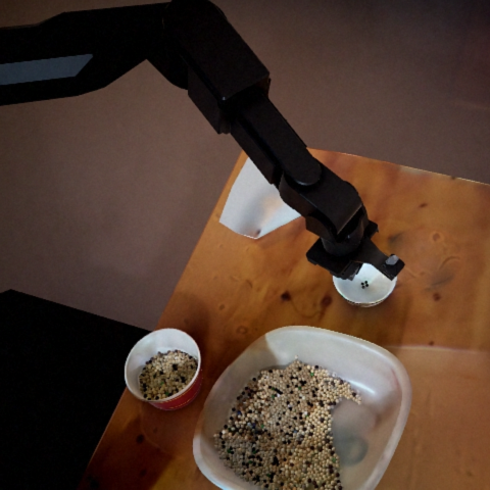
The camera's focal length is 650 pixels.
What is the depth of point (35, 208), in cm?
217.8
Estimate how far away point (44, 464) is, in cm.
144.9
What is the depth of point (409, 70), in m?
2.532
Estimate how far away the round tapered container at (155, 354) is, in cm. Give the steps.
Actual size ≈ 12.4 cm
Edge pixels: (163, 328), (163, 409)
Apparent size = 409 − 328 = 81 px
Depth = focal length × actual size / apparent size = 650 × 12.4 / 81 = 99.5 cm
